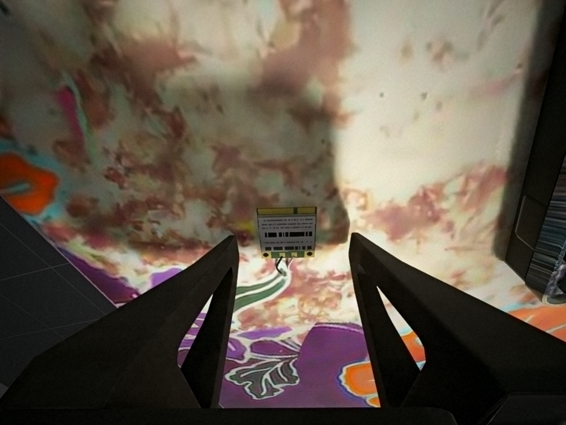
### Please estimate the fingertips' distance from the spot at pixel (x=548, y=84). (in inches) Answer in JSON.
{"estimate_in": 4.2}

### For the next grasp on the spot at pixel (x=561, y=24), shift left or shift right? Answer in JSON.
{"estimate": "right"}

